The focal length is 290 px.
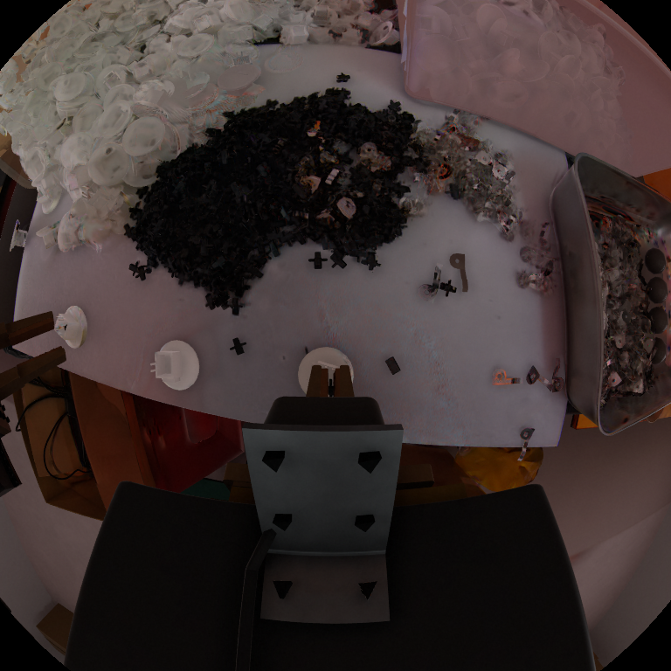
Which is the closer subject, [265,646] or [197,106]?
[265,646]

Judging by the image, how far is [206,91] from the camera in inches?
6.20

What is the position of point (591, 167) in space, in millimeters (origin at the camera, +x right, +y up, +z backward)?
(191, 126, -135)

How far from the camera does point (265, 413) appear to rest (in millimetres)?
175

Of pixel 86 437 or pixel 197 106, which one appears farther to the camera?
pixel 86 437

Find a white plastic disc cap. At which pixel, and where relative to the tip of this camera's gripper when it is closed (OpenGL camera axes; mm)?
[76, 314], offset (-202, 36, -30)

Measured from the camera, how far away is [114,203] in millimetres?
157

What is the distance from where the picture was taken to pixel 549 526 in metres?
0.054

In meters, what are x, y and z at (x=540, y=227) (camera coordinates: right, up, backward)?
(0.154, 0.081, -0.174)

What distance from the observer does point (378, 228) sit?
0.170 meters

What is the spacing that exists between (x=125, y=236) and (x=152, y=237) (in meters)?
0.034

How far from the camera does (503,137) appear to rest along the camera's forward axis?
0.567ft

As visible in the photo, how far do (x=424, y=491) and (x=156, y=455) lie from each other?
0.657 meters

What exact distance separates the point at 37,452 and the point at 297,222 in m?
0.711

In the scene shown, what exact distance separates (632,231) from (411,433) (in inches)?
12.17

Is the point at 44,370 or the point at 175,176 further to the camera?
the point at 175,176

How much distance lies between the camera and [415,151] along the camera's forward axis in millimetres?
167

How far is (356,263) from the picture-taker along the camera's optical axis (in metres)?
0.174
